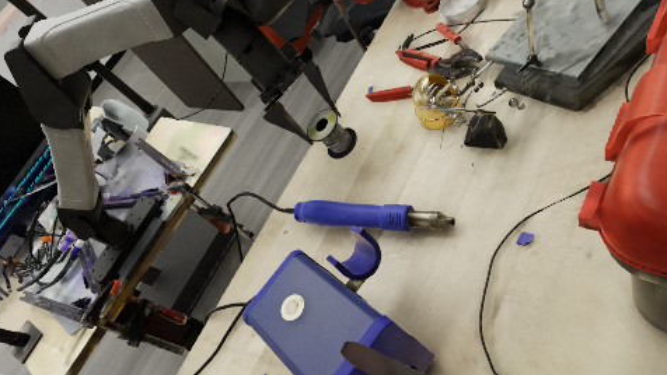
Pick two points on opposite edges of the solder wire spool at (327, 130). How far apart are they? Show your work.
Real size ~ 7.5 cm
Endpoints: (313, 116), (349, 152)
Size in pixels = sqrt((349 - 313)**2 + (152 - 116)**2) = 51 px
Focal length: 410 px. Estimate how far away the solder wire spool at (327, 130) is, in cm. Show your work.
Depth = focal length * real size / size in pixels = 410 * 7.5 / 51 = 60.3 cm
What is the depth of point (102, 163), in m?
1.052
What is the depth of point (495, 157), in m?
0.549
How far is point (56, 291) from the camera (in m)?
0.955
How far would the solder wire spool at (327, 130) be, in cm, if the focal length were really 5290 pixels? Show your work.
Depth = focal length * real size / size in pixels = 5290 * 7.5 / 51 = 777.9 cm
